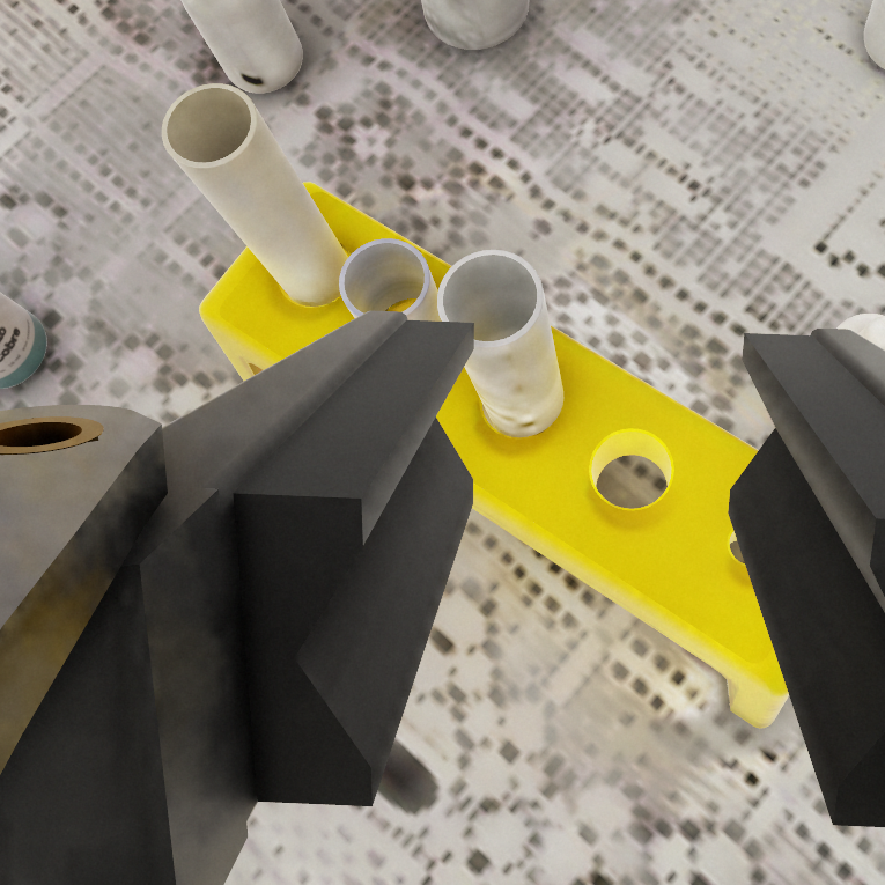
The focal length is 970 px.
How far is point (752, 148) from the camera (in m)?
0.269
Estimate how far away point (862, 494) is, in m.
0.060
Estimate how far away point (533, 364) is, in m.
0.163
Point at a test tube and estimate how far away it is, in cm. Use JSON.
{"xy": [229, 179], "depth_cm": 16.1}
